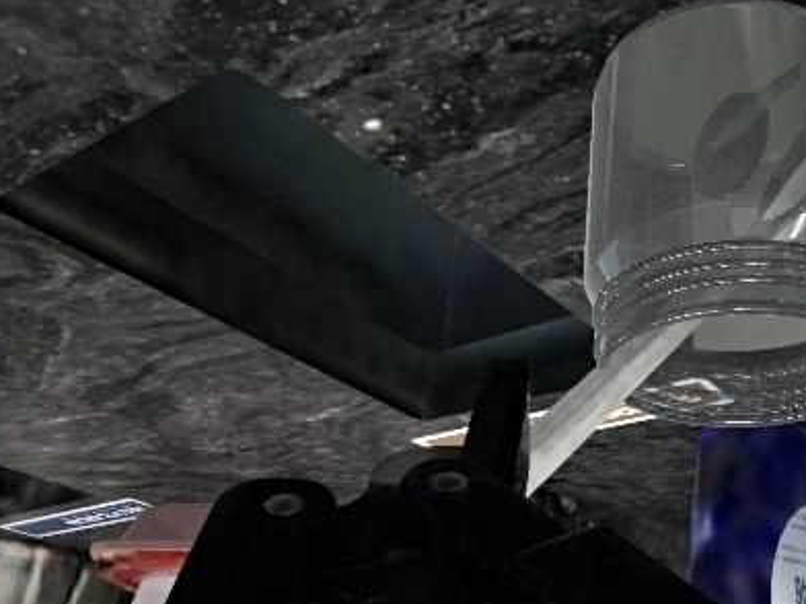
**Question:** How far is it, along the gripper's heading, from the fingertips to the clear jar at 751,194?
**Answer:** approximately 4.1 centimetres

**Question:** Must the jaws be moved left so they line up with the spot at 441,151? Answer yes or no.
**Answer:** yes

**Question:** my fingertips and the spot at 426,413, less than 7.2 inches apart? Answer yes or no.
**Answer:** no

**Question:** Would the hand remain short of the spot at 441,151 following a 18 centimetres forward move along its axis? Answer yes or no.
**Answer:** no

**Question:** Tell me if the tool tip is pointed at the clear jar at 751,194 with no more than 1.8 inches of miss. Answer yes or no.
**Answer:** yes

